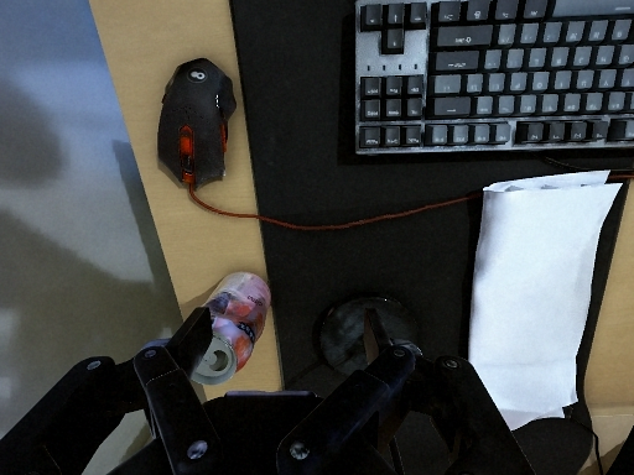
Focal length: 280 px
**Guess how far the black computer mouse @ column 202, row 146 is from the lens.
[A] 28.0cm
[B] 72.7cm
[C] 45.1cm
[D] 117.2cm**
A

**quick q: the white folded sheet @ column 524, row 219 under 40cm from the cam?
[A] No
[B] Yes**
B

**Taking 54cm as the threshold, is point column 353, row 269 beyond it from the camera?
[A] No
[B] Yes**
A

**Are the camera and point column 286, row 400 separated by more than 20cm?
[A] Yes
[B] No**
B

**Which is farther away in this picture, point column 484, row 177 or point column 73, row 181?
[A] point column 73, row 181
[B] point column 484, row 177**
A

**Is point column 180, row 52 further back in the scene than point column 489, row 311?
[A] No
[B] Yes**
A

